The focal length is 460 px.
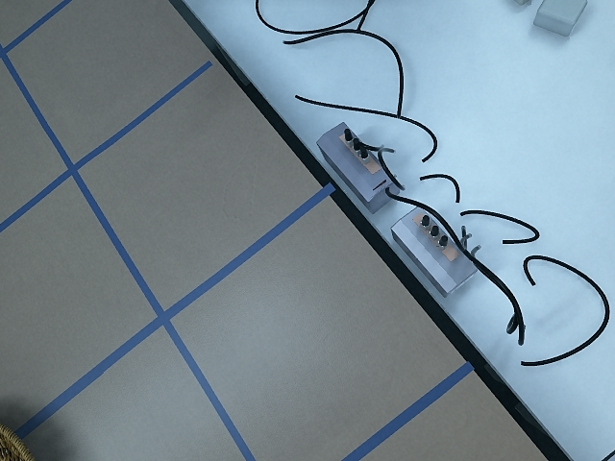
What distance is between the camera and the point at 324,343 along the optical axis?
48.8 centimetres

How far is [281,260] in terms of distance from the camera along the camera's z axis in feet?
1.71

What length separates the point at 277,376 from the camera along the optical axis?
49.2 centimetres

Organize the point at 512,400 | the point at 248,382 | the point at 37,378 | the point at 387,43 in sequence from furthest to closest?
1. the point at 512,400
2. the point at 387,43
3. the point at 37,378
4. the point at 248,382

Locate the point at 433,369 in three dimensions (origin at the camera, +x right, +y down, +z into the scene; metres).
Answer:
(0.127, 0.139, 0.458)

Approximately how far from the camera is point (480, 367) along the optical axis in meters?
1.12

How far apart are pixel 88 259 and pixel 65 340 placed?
98 millimetres

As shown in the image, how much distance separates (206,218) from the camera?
0.55 meters

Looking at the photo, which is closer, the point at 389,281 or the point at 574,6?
the point at 389,281

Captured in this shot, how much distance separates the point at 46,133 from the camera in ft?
2.09

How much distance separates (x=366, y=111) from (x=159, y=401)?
446 mm

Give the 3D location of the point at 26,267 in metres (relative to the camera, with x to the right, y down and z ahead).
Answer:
(-0.352, 0.046, 0.594)

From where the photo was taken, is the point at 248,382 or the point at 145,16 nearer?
the point at 248,382

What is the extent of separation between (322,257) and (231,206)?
128 mm

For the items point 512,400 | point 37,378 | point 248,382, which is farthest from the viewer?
point 512,400

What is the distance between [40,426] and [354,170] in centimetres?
46.8

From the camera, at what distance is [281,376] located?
0.49 metres

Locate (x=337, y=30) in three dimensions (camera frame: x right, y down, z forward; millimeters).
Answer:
(44, -287, 660)

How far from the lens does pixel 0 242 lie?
612mm

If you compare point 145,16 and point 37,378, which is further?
point 145,16

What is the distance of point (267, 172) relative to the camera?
21.61 inches

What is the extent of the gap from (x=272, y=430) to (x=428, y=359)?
177 mm
